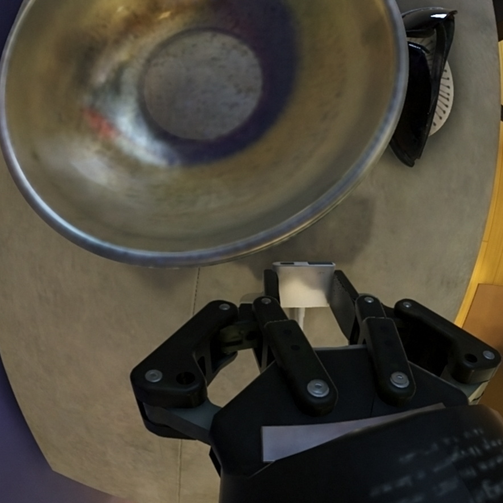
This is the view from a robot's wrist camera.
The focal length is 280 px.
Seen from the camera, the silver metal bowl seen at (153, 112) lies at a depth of 16.1 cm.
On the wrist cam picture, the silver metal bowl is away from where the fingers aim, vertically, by 10.5 cm up.
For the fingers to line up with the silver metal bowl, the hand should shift 9.4 cm left.
